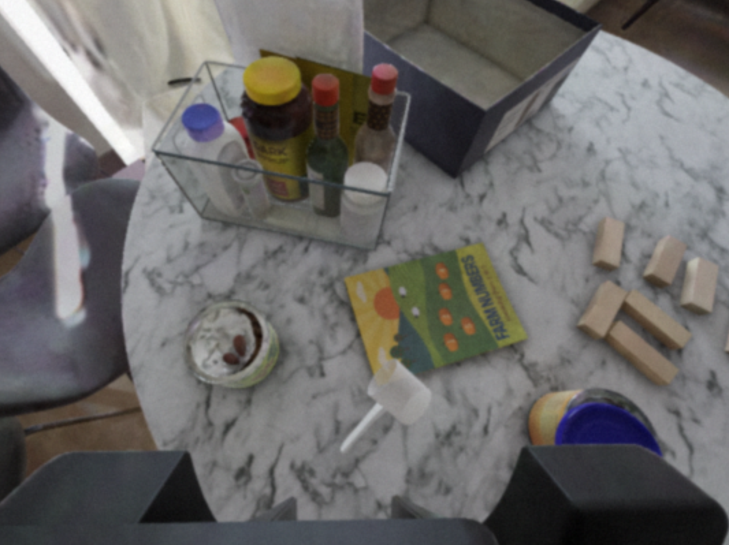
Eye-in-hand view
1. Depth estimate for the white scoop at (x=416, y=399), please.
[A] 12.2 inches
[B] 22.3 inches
[A] 12.2 inches
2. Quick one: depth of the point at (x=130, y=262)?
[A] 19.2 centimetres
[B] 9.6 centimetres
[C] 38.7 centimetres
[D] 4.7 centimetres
[C] 38.7 centimetres
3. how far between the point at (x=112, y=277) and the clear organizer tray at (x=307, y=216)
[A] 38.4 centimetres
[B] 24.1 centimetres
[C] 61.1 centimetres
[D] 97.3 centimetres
[C] 61.1 centimetres
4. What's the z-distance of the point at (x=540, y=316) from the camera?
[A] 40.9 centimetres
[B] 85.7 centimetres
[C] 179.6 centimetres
[A] 40.9 centimetres
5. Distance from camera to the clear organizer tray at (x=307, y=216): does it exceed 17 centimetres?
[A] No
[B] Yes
[B] Yes
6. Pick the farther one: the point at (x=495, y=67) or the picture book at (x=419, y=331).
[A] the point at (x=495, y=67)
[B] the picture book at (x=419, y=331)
[A] the point at (x=495, y=67)
